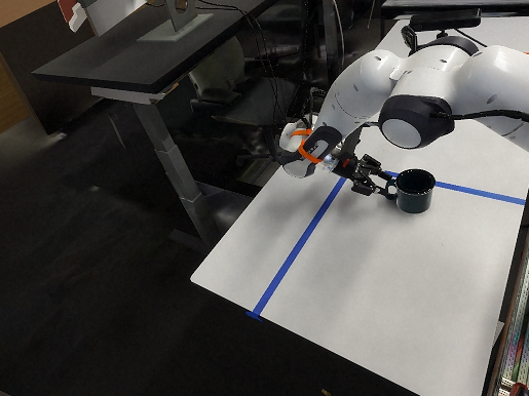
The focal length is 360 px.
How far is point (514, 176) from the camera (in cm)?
105.4
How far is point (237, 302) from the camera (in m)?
0.976
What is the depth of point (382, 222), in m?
1.051
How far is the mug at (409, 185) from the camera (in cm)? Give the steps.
Real size ~ 12.6 cm
Edges: (404, 211), (413, 169)
Size in the image = sqrt((413 - 404)**2 + (211 - 169)**2) = 43 px
Depth = focal length * real size / size in the image = 360 * 12.6 / 43 = 105.5 cm
